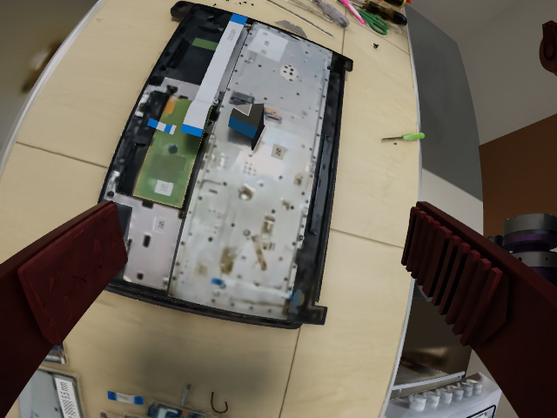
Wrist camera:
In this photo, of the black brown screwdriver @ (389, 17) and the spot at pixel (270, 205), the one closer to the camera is the spot at pixel (270, 205).
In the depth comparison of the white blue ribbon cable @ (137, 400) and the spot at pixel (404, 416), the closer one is the white blue ribbon cable @ (137, 400).
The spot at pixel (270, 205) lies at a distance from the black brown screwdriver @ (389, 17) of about 48 centimetres.
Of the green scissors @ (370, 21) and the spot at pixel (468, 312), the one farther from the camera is the green scissors @ (370, 21).
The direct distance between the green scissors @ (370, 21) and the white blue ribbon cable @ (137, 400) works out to 69 centimetres.
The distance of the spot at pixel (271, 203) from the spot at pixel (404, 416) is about 61 centimetres.
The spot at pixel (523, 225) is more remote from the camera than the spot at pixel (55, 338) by 28 centimetres.
